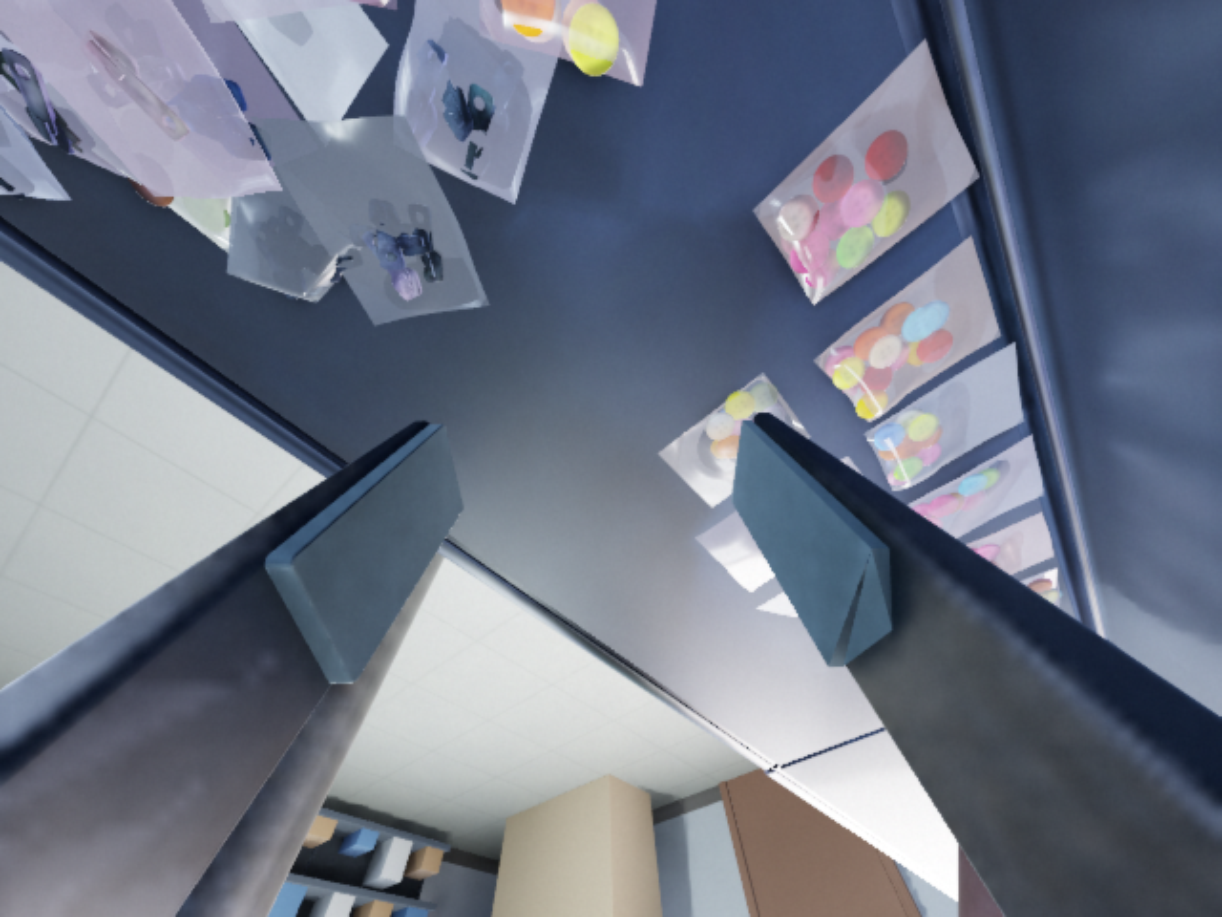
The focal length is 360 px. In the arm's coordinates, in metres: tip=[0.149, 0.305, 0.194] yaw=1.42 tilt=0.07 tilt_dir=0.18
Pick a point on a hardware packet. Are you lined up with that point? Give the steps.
Hardware packet: pixel (401, 213)
Going straight down, the gripper lands at: (594, 356)
Offset right in the picture ≈ -0.069 m
Offset up in the picture ≈ 0.056 m
Picture right, in the arm's axes = (cos(yaw), sin(yaw)) = (cos(1.42), sin(1.42)) = (0.150, 0.989)
Picture up, in the arm's axes = (-sin(yaw), cos(yaw)) = (-0.989, 0.150)
Move = offset right × picture right + offset up × picture up = -0.069 × (0.150, 0.989) + 0.056 × (-0.989, 0.150) = (-0.066, -0.060) m
Target = tip + move = (0.149, 0.305) + (-0.066, -0.060) = (0.083, 0.245) m
Length of the move = √((-0.066)² + (-0.060)²) = 0.089 m
Lined up (within 0.02 m)? 0.089 ≥ 0.02, so no
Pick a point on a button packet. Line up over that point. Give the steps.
Button packet: pixel (877, 367)
Going straight down, the gripper lands at: (594, 356)
Offset right in the picture ≈ 0.129 m
Offset up in the picture ≈ -0.006 m
Picture right, in the arm's axes = (cos(yaw), sin(yaw)) = (cos(1.42), sin(1.42)) = (0.150, 0.989)
Picture up, in the arm's axes = (-sin(yaw), cos(yaw)) = (-0.989, 0.150)
Move = offset right × picture right + offset up × picture up = 0.129 × (0.150, 0.989) + (-0.006) × (-0.989, 0.150) = (0.025, 0.127) m
Target = tip + move = (0.149, 0.305) + (0.025, 0.127) = (0.174, 0.432) m
Length of the move = √(0.025² + 0.127²) = 0.129 m
Lined up already (within 0.02 m)? 0.129 ≥ 0.02, so no
